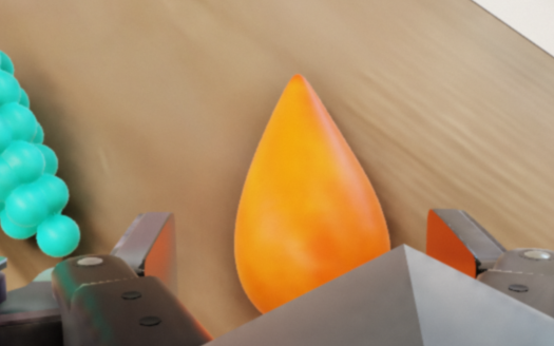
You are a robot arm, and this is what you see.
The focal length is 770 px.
- Depth comparison between the surface at (376, 130) and the surface at (507, 285): which is farther?
- The surface at (376, 130).
- Out of the surface at (137, 4) and the surface at (130, 238), which one is the farther away?
- The surface at (137, 4) lies farther out.
- camera to the surface at (317, 274) distance pls
Report lengths in cm.
- 18.2 centimeters or so.
- If you measured straight from the surface at (376, 130) to the surface at (137, 4) with a ruler, what would you get, in cm?
- approx 9.1 centimeters
- Let me know the depth of the surface at (328, 329). Report lengths in cm.
- Approximately 3.1 centimeters.
- Depth to the surface at (122, 150), please. Report lengths in cm.
- Somewhere near 22.7 centimeters.
- How long would a straight line from the surface at (507, 285) to the surface at (328, 329) be, in cm?
- 6.9 centimeters
